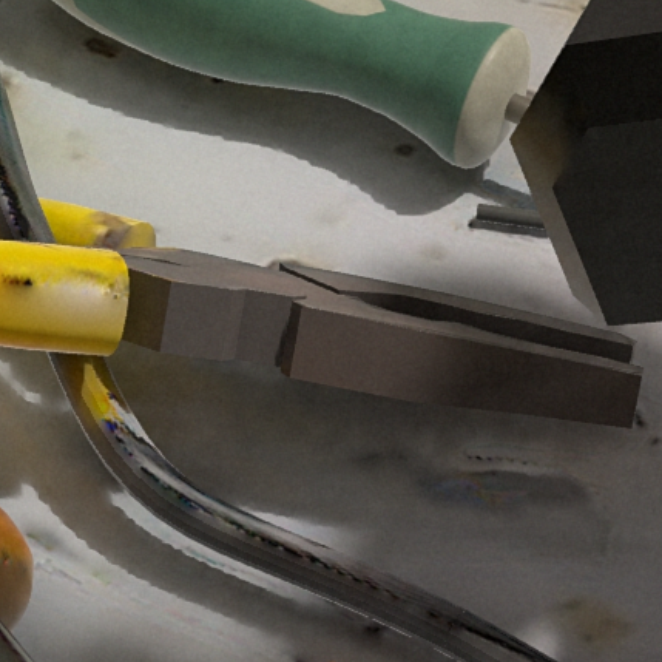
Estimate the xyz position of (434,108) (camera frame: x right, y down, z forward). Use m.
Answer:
(0.017, -0.037, 0.467)

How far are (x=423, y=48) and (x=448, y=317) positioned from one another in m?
0.058

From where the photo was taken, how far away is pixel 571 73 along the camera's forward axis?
0.248 metres

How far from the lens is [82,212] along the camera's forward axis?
0.438 m

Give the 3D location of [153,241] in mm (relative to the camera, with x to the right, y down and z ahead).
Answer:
(-28, -14, 443)

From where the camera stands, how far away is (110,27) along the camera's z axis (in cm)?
48.8

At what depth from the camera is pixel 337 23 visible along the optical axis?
473 mm

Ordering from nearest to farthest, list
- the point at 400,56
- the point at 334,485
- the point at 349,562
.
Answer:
1. the point at 349,562
2. the point at 334,485
3. the point at 400,56

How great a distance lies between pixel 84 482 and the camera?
42.6cm

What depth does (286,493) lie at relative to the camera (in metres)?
0.427

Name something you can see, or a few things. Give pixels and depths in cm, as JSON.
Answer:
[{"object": "yellow handled pliers", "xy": [145, 303], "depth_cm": 41.2}]

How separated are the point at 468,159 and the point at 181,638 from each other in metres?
0.109

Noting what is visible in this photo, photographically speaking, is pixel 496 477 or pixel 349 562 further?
pixel 496 477

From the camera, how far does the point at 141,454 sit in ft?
1.349

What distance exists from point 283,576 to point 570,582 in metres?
0.045

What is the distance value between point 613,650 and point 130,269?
0.090m

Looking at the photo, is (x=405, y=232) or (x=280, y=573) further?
(x=405, y=232)

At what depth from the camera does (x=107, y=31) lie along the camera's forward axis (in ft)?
1.611
